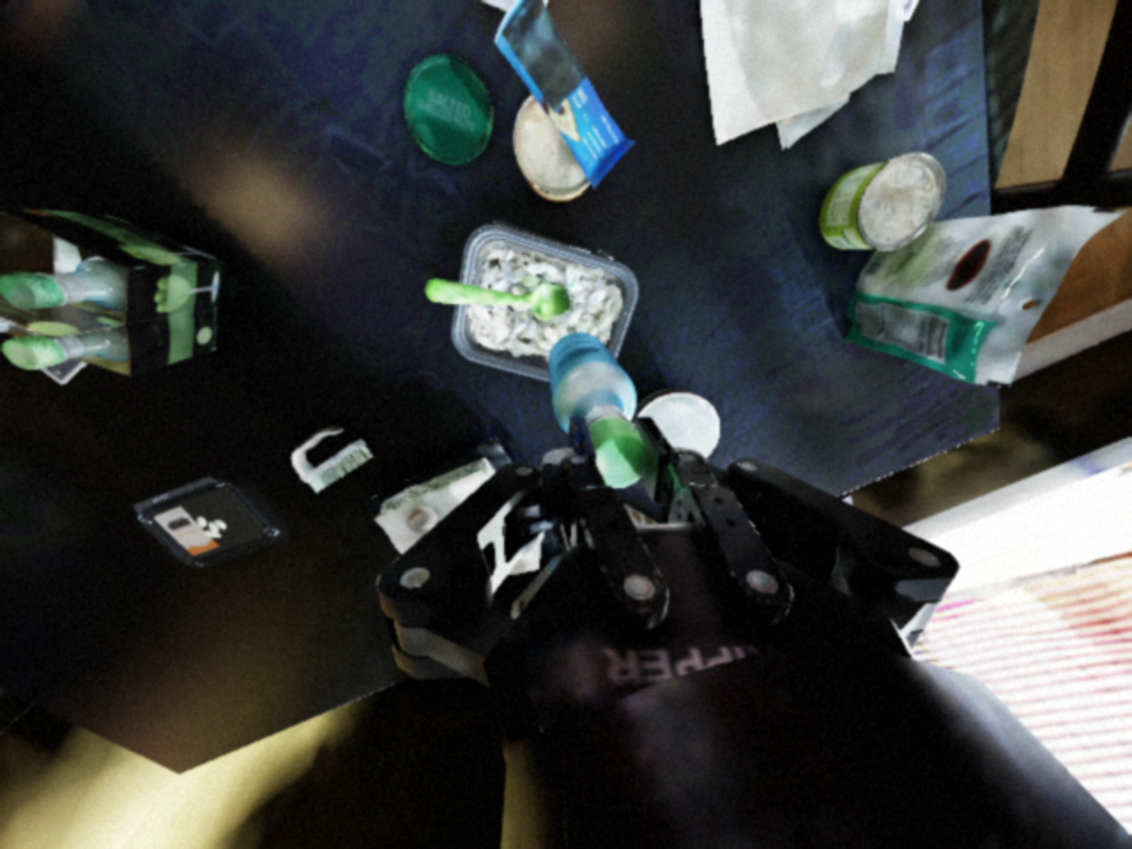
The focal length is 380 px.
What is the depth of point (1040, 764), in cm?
3.7
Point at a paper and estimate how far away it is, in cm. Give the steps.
Pixel: (761, 82)
Edges: (707, 72), (876, 72)
Size in the image = 876 - 707 = 169 px
True size ≈ 15.8 cm
Depth = focal length * true size / size in the image = 380 * 15.8 / 169 = 35.5 cm
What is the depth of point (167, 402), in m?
0.503
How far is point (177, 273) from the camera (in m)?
0.382
